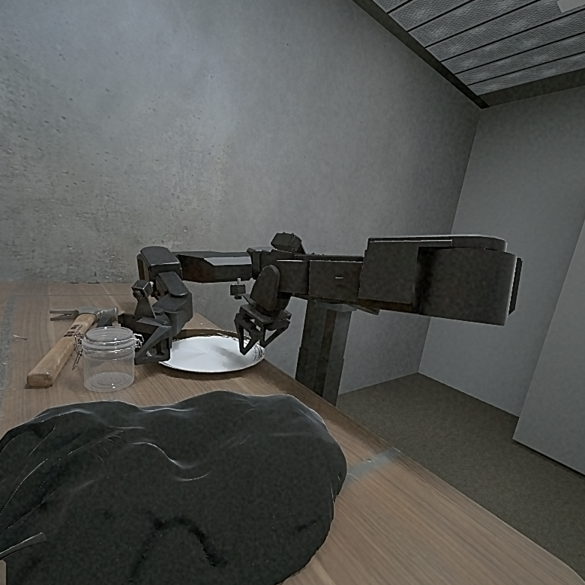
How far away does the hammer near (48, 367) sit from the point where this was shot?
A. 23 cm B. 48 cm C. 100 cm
B

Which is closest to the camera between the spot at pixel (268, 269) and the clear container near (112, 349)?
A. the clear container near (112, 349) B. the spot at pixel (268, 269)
A

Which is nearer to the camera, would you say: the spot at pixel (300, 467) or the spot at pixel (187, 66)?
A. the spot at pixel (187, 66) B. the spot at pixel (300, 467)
B

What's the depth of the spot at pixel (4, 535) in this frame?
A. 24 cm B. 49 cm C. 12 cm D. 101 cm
A

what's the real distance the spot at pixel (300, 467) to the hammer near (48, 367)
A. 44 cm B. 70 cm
A

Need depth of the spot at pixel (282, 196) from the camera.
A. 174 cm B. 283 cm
A

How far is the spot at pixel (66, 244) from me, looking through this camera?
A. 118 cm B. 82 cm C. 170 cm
A

